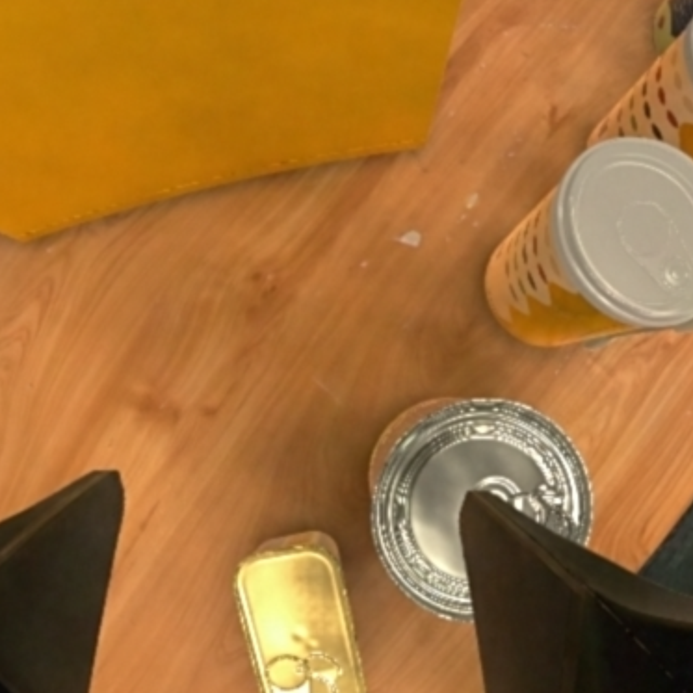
Question: Could you tell me how far apart the gold-lidded sardine can located at 294,623 and the spot at pixel 97,513 really are?
A. 0.427 m
B. 0.195 m
Answer: B. 0.195 m

Question: How much more depth does the gold-lidded sardine can located at 294,623 have than the spot at pixel 500,684?
A. 0.177 m
B. 0.111 m
Answer: A. 0.177 m

Question: Let me know how far beyond the spot at pixel 97,513 the spot at pixel 123,472 sits along the viewing direction.
A. 0.369 m
B. 0.219 m
C. 1.045 m
D. 0.621 m
Answer: B. 0.219 m

Question: Determine the distance from the spot at pixel 238,491 to the spot at pixel 305,108.
A. 0.202 m
B. 0.389 m
Answer: A. 0.202 m

Question: Note to self: check how much farther the spot at pixel 238,491 is from the camera than the spot at pixel 305,108.
A. 0.035 m
B. 0.064 m
Answer: B. 0.064 m

Question: How far is the spot at pixel 123,472 located from the spot at pixel 500,684?
A. 0.174 m
B. 0.281 m
Answer: B. 0.281 m

